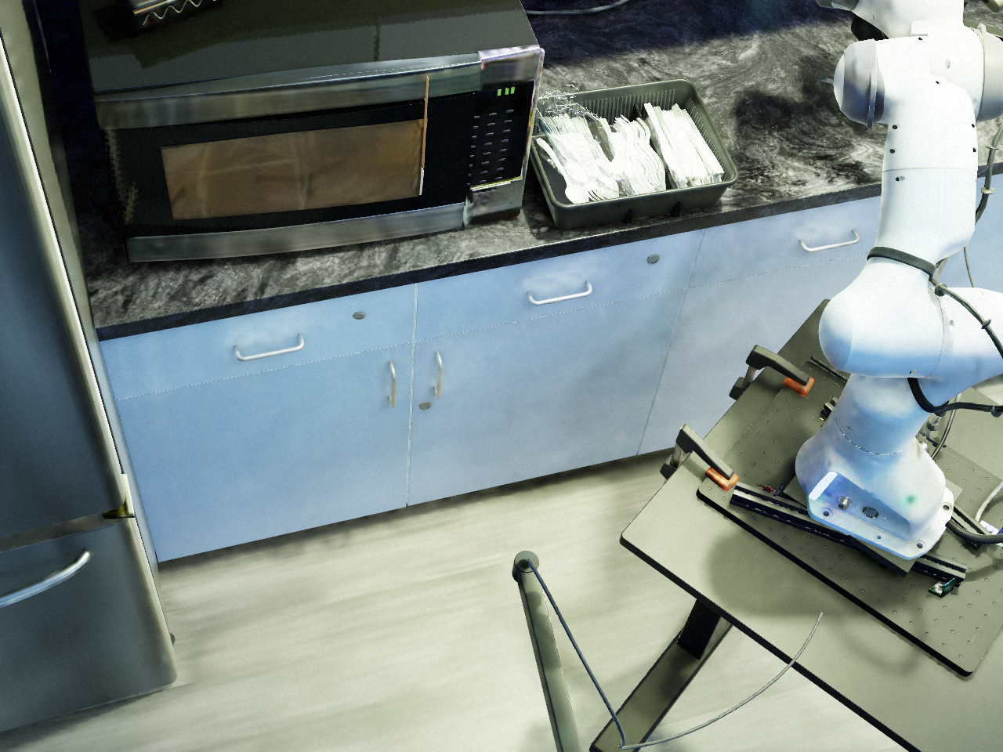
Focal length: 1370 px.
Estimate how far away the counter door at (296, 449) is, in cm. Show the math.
Real size ~ 48.1 cm
Edges: (136, 481), (409, 428)
Size in pixels = sqrt((409 - 136)**2 + (481 - 428)**2) = 278 px
Distance = focal length * real size / size in pixels = 1370 * 48.1 / 278 = 237.0 cm
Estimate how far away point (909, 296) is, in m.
1.62
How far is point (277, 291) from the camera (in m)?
2.04
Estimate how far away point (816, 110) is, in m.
2.36
